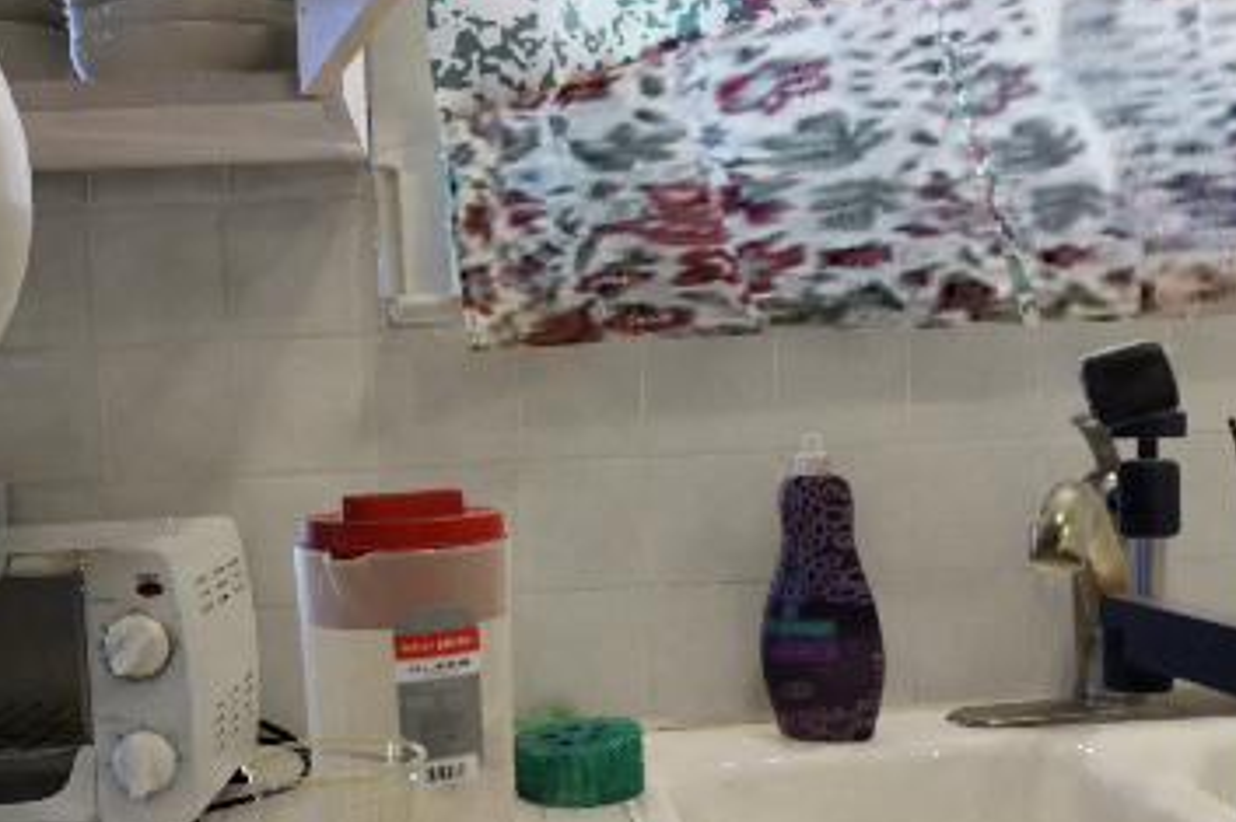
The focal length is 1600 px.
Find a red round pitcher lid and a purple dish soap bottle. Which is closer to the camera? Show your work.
Red round pitcher lid: at (362, 522), depth ≈ 87.8 cm
Purple dish soap bottle: at (835, 610), depth ≈ 123.0 cm
Depths: 87.8 < 123.0
Closer to the camera: red round pitcher lid
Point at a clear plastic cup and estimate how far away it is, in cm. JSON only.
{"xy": [320, 785], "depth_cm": 75.5}
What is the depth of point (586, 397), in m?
1.316
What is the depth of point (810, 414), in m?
1.329
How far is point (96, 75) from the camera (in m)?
1.103
